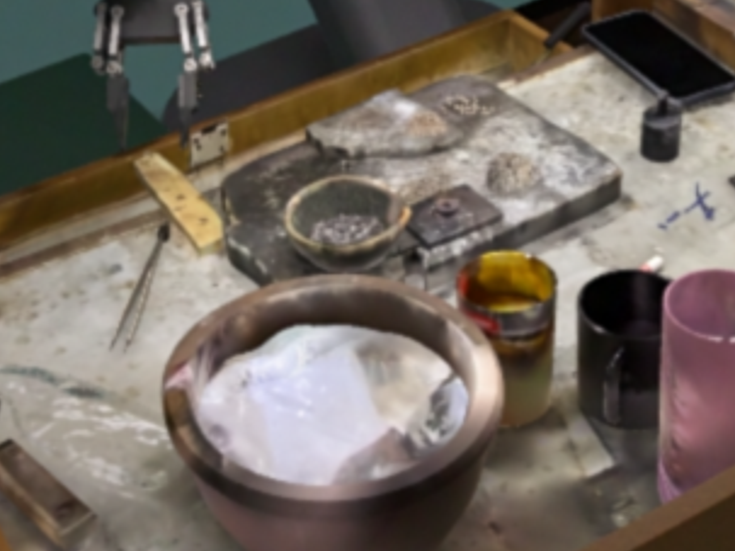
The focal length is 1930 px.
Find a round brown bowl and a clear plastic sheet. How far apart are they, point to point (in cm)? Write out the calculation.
Round brown bowl: pixel (255, 394), depth ≈ 135.1 cm
Clear plastic sheet: pixel (141, 442), depth ≈ 141.2 cm
Offset in the image plane ≈ 9.5 cm
Depth offset = 141.2 - 135.1 = 6.1 cm
Total distance = sqrt(offset in the image plane^2 + depth offset^2) = sqrt(9.5^2 + 6.1^2) = 11.3 cm
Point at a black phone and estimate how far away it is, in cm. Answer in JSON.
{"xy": [682, 78], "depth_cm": 174.4}
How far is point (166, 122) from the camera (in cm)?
262.7
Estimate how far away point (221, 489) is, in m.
1.243
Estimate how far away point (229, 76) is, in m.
2.675
